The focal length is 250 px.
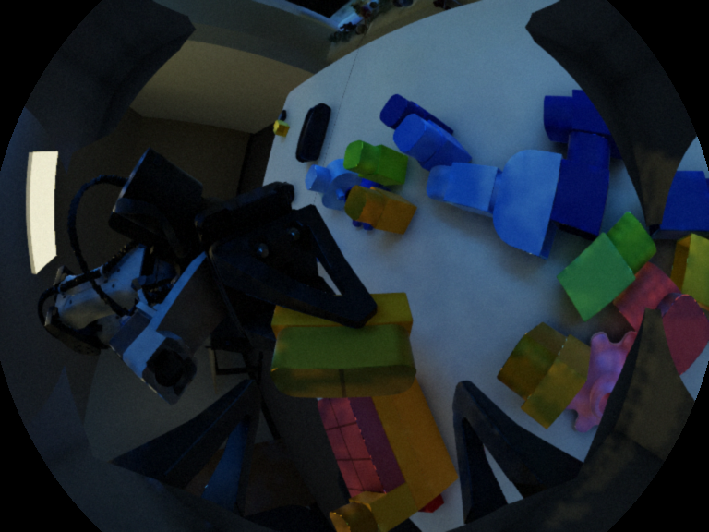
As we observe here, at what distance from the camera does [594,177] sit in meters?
0.085

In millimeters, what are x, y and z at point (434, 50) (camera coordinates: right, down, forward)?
(91, -247, 205)

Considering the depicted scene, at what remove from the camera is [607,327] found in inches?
3.73

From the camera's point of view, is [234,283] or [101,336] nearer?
[234,283]

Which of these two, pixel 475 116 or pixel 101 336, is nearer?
pixel 475 116

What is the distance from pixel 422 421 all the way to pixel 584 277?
0.173 m

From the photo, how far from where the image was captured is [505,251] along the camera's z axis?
6.31 inches

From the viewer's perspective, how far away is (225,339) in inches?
13.57

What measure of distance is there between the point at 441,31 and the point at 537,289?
295mm

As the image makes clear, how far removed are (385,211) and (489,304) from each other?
116mm

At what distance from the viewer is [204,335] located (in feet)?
0.449

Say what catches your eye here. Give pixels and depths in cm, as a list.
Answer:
- round light blue block [534, 193]: 11.7 cm
- yellow-orange block [360, 366]: 8.9 cm
- green block [584, 275]: 9.2 cm
- dark blue block [580, 166]: 9.1 cm
- small blue block [453, 180]: 16.4 cm

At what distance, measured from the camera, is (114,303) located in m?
0.124

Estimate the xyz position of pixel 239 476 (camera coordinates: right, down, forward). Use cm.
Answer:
(-4.4, 8.0, 6.5)

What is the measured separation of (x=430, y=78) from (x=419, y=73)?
2.3cm

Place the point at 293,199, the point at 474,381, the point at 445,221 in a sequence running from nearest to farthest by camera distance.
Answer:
the point at 474,381
the point at 445,221
the point at 293,199

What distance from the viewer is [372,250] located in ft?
0.927

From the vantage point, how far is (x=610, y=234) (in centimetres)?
8.2
